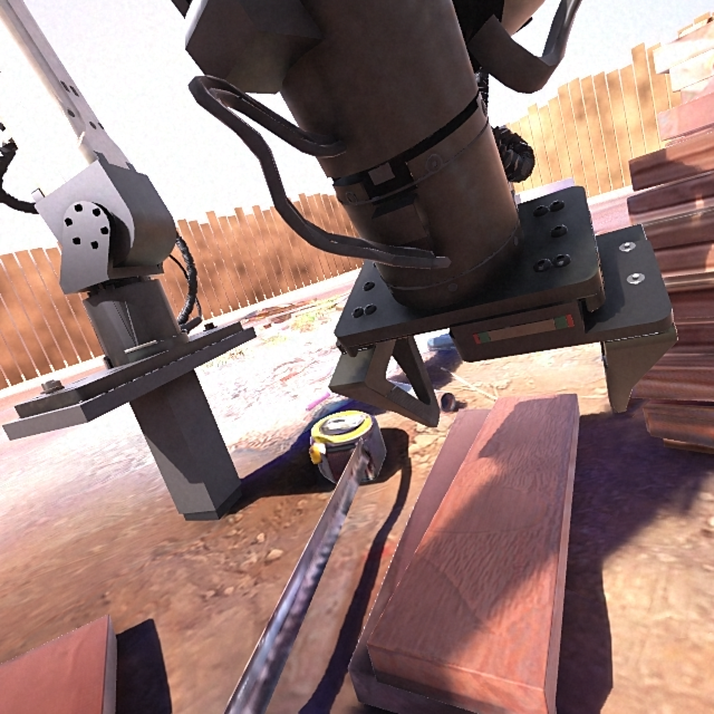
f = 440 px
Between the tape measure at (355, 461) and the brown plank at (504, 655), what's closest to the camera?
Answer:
brown plank
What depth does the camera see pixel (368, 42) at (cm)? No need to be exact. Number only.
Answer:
11
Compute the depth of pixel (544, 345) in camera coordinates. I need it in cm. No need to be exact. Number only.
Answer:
16
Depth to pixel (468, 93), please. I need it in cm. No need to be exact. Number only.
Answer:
13
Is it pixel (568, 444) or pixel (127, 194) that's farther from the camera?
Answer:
pixel (127, 194)
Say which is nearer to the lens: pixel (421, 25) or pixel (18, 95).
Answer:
pixel (421, 25)
